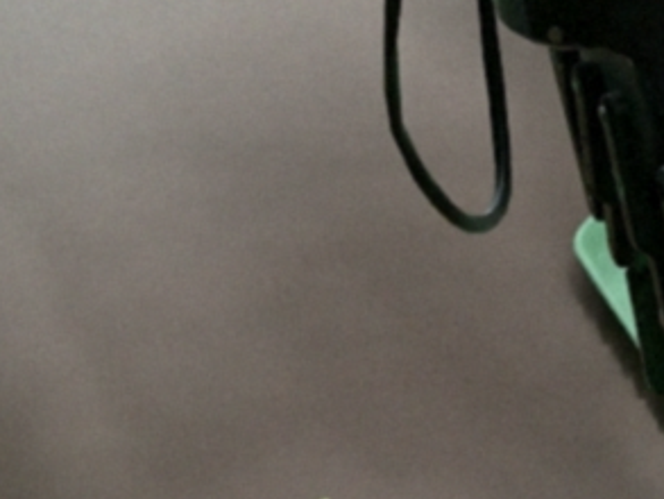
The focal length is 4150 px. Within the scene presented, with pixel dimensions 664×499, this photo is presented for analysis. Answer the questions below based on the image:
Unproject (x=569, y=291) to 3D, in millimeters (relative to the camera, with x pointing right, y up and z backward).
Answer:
(79, -14, -1379)

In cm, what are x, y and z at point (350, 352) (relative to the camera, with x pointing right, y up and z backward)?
(0.6, -3.4, -137.1)

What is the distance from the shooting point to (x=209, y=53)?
1.645m

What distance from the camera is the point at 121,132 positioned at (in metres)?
1.588

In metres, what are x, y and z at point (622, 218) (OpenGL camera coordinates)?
(0.079, 0.008, -1.131)

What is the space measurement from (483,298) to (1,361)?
16.9 cm

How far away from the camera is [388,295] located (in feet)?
4.609

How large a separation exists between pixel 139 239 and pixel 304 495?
23.0cm

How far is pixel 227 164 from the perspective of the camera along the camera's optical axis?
153.8 cm

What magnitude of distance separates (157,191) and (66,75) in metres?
0.141

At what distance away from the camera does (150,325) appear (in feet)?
4.669

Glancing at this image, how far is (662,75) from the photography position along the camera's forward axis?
3.469ft

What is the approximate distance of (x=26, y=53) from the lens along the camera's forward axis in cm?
168.7

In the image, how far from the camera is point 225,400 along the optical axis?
4.455 feet

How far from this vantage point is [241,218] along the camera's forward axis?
1.490 m
